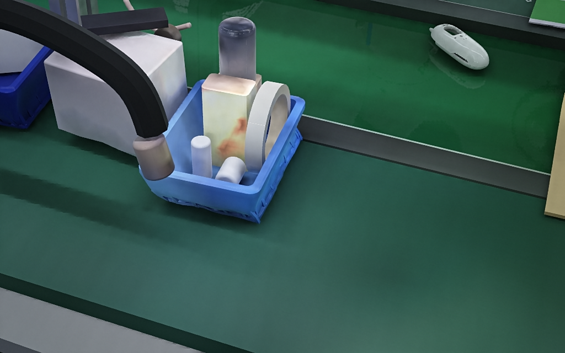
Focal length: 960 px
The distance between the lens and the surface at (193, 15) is 130cm.
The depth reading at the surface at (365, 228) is 94cm.
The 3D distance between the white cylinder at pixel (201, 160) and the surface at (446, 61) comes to 41cm.
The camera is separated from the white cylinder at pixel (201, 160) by 97cm.
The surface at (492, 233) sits 94cm from the camera.
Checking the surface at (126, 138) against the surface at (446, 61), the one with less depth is the surface at (126, 138).
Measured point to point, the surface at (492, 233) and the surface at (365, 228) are 12cm apart.
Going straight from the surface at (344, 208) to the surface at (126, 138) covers 24cm.
